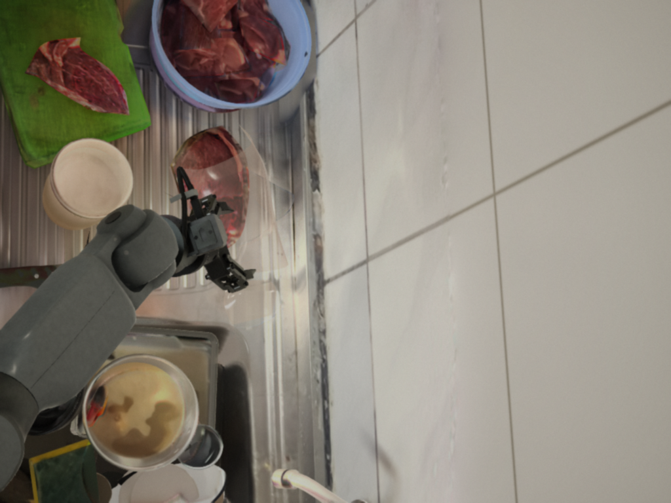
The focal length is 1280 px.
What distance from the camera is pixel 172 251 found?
149.9 centimetres

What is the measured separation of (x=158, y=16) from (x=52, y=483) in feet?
2.265

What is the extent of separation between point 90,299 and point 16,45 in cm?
58.1

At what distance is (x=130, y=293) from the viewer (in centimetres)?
147.4

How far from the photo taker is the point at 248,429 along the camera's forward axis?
1.867 meters

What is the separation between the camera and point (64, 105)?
184.1 cm

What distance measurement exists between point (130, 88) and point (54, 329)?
61.1 cm

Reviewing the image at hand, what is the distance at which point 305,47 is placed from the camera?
193.0cm

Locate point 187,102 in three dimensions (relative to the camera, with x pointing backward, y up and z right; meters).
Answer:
(-1.896, 0.221, -0.220)

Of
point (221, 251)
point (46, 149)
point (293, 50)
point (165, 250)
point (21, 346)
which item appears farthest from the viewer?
point (293, 50)

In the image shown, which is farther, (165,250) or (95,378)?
(95,378)

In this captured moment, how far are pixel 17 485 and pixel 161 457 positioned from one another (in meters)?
0.224

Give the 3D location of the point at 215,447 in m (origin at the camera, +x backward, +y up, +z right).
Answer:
(-1.828, -0.280, -0.171)

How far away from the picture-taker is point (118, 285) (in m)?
1.448

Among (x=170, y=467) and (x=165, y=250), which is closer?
(x=165, y=250)

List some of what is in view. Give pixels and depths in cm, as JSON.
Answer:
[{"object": "cream-white container", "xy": [87, 187], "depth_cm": 172.8}, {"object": "red raw meat slice", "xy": [61, 61], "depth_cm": 184.1}, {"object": "metal bowl", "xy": [142, 395], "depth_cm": 181.3}]

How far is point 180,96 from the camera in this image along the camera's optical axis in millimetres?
1893

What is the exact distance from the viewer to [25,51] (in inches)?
72.21
